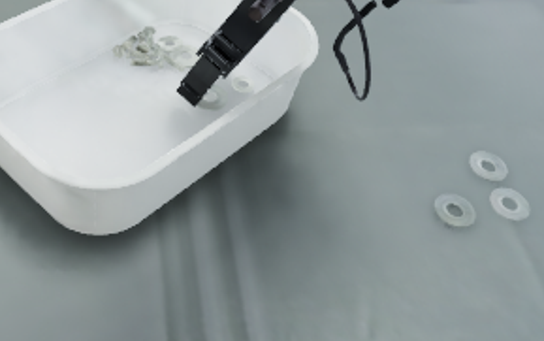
Prompt: does the white plastic tub at (95, 138) sit further than 32 inches away from the lens
Response: no

Prompt: Let me know the depth of the large washer at (464, 223). Round it.
Response: 20 inches

Prompt: In the actual world, the white plastic tub at (95, 138) is how far from the large washer at (464, 223)? Round it.
Response: 10 inches

